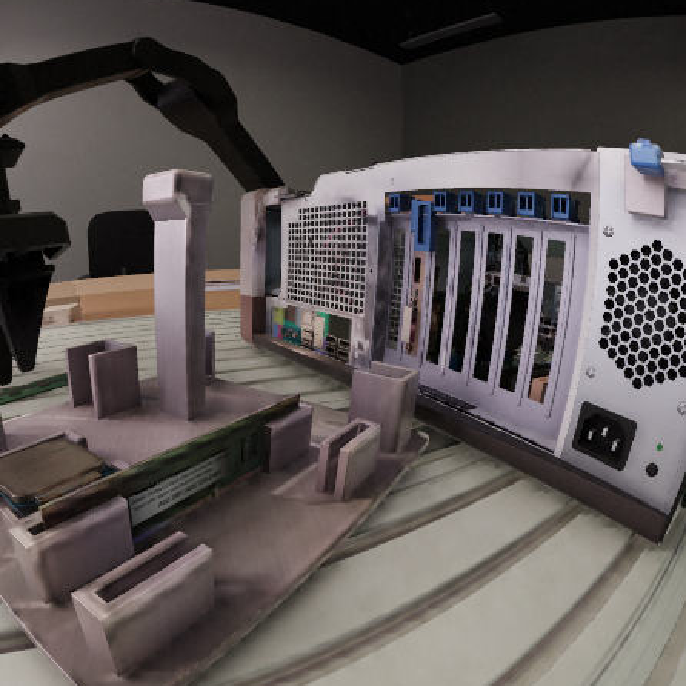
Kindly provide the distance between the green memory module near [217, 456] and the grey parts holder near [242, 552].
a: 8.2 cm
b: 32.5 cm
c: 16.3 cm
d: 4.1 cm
d
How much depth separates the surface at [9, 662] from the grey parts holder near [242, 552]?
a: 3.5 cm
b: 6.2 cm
b
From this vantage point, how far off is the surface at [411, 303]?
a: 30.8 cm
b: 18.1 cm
a
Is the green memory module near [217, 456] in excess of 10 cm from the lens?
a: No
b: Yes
b
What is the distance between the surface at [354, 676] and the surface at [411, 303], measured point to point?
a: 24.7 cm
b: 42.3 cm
a
